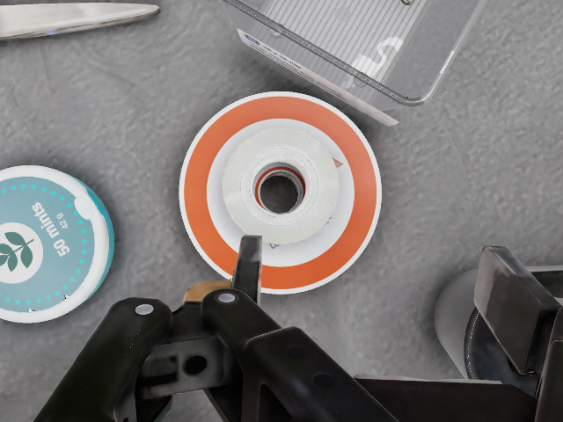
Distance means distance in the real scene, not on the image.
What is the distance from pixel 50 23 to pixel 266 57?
114 mm

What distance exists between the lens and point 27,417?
264 mm

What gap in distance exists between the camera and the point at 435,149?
275mm

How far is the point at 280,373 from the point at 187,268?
0.615ft

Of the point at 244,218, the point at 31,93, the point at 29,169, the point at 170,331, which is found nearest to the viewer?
the point at 170,331

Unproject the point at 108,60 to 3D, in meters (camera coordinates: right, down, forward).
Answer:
(-0.093, -0.081, 0.267)

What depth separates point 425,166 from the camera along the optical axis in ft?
0.90

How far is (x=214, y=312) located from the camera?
0.368 ft

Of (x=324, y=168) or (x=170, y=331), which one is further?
(x=324, y=168)

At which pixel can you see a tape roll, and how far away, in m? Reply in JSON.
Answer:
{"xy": [261, 155], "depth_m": 0.226}

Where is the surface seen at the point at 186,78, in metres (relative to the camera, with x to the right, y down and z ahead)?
(-0.051, -0.071, 0.269)

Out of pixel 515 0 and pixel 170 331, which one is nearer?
pixel 170 331

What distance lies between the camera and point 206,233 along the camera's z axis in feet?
0.80

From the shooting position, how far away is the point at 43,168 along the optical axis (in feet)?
0.81

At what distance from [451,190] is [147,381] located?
0.21 metres

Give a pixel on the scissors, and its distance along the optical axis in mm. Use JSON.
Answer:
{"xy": [18, 19], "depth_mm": 257}

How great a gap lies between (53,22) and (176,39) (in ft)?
0.21

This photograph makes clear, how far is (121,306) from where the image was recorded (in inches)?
4.42

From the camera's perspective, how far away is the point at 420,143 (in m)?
0.27
